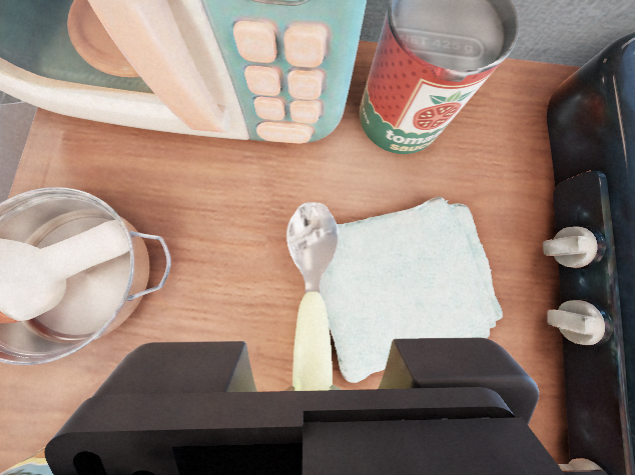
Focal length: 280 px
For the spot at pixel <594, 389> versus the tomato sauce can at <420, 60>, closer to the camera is the tomato sauce can at <420, 60>.
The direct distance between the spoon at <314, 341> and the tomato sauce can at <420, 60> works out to six inches.
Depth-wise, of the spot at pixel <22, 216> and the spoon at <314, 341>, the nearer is the spoon at <314, 341>.
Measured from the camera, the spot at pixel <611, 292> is six inches away.
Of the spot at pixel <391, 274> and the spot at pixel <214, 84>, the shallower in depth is the spot at pixel <214, 84>.
